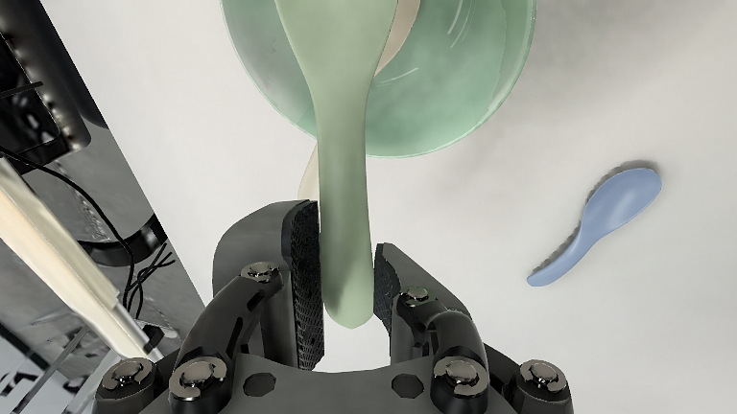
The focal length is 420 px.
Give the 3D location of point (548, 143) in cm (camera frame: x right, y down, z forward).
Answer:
(12.7, -4.5, 29.5)

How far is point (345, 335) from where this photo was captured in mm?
568

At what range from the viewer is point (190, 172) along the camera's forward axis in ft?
1.379

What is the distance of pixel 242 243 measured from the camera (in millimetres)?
108

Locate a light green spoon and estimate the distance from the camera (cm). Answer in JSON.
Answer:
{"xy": [334, 55], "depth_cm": 12.1}

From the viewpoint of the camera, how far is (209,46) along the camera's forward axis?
31.4 cm

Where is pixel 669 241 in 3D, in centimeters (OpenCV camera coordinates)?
(23.3, 2.6, 32.5)

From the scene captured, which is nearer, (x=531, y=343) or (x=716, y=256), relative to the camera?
(x=716, y=256)

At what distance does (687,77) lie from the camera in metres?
0.243

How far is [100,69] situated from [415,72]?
276 mm

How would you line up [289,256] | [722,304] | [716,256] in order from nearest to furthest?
[289,256], [716,256], [722,304]

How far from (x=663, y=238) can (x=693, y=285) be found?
0.208 feet

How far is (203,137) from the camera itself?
1.250 ft

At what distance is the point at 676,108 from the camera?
0.843ft

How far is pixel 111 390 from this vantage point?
0.082 m

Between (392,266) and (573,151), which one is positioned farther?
(573,151)

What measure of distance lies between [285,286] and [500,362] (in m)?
0.054

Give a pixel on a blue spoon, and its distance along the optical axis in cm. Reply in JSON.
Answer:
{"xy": [617, 208], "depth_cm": 31.2}

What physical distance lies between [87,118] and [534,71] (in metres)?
0.866
